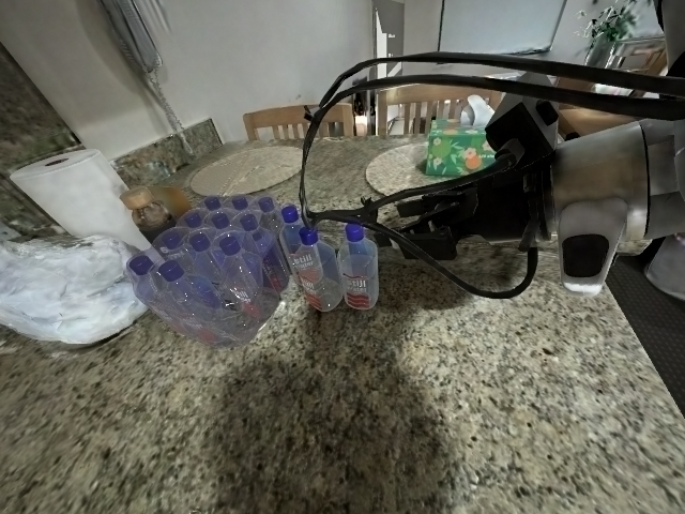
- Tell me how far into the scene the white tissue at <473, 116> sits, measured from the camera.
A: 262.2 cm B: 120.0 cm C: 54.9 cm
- C
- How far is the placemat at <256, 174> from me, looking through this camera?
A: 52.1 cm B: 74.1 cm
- B
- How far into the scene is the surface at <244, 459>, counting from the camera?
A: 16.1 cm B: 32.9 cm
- B
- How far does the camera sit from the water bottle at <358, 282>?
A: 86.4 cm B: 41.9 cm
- B
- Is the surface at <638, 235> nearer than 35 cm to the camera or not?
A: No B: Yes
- B
